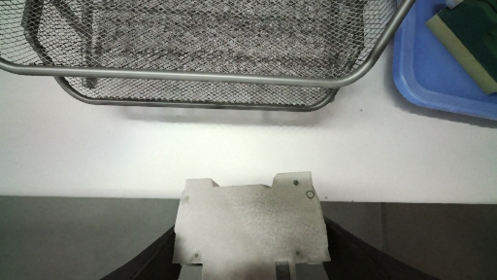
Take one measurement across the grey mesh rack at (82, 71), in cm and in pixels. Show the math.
Physical size ≈ 23.6 cm
Edges: (5, 55), (380, 55)
Size in pixels = 380 − 5 = 375 px
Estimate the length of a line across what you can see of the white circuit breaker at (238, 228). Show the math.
Physical size ≈ 7.5 cm
Edges: (175, 233), (325, 223)
Size in pixels = √((325 − 175)² + (233 − 223)²) = 150 px
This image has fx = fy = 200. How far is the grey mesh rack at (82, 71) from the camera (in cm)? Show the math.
Depth = focal length × physical size ÷ size in pixels = 200 × 23.6 ÷ 375 = 12.6 cm
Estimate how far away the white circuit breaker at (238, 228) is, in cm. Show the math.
Depth = focal length × physical size ÷ size in pixels = 200 × 7.5 ÷ 150 = 10.0 cm
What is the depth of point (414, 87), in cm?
20.7
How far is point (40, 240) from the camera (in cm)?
88.4
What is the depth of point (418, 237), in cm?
74.9
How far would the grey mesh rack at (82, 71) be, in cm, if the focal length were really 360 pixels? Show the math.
Depth = focal length × physical size ÷ size in pixels = 360 × 23.6 ÷ 375 = 22.7 cm
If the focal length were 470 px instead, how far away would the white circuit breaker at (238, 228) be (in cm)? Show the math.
Depth = focal length × physical size ÷ size in pixels = 470 × 7.5 ÷ 150 = 23.5 cm
